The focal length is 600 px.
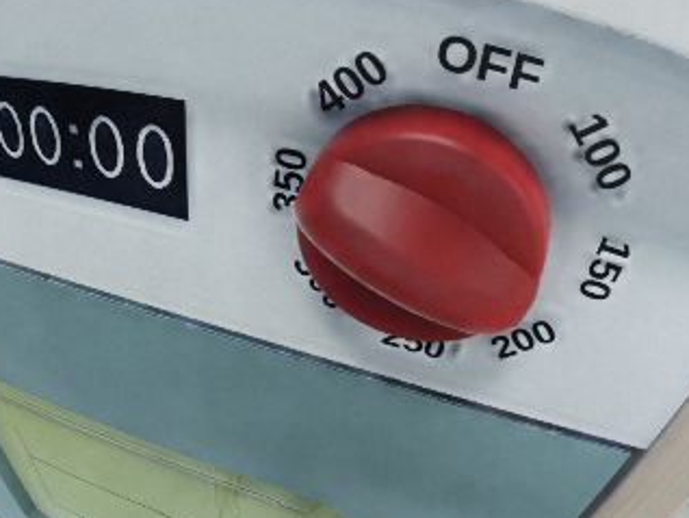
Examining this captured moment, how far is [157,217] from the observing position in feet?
0.358

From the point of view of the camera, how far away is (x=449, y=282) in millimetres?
80

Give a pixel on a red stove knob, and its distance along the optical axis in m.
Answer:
(397, 243), 0.079 m

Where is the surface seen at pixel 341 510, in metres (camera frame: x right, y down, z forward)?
(-0.001, 0.068, 0.153)

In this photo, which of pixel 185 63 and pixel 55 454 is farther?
pixel 55 454

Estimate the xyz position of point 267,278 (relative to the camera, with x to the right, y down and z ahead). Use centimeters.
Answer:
(-1.4, 0.4, 11.0)

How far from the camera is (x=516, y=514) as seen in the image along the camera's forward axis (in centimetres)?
13.3

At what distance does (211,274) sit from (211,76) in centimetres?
4.0

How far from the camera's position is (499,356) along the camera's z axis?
0.346 feet

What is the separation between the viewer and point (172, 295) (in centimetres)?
12.1

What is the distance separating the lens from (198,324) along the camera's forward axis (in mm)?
125

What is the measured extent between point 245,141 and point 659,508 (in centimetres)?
11.7

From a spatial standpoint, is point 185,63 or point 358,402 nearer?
point 185,63

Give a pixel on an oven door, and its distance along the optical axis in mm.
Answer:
(146, 488), 200 mm

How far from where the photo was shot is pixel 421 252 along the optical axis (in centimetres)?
7.9

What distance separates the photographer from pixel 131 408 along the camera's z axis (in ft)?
0.499

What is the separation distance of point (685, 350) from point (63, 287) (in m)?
0.131
